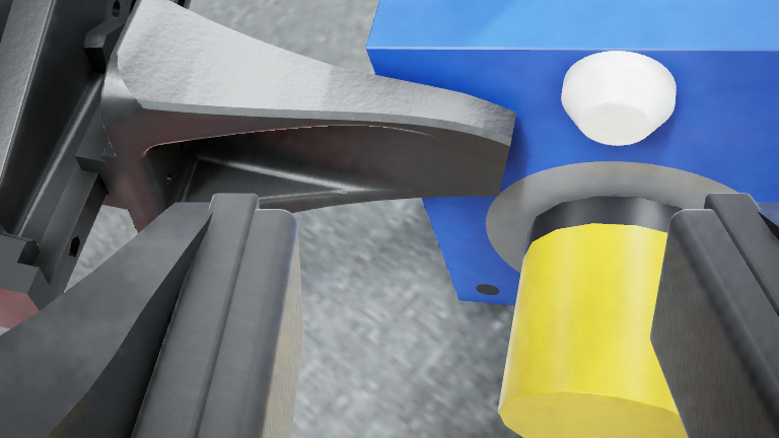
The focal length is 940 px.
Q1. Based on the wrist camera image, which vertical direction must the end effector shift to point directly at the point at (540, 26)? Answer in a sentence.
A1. That's a move up.

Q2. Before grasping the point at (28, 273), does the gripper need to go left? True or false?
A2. True

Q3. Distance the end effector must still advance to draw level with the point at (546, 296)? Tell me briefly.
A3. Something like 1.8 inches.

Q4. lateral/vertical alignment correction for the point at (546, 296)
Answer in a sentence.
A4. Slide 0.7 inches to the right and 1.4 inches down.

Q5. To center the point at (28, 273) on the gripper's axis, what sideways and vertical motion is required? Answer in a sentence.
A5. The sideways and vertical offset from the gripper's axis to the point at (28, 273) is 2.8 inches to the left and 0.7 inches down.

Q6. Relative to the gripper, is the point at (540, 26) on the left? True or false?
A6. False

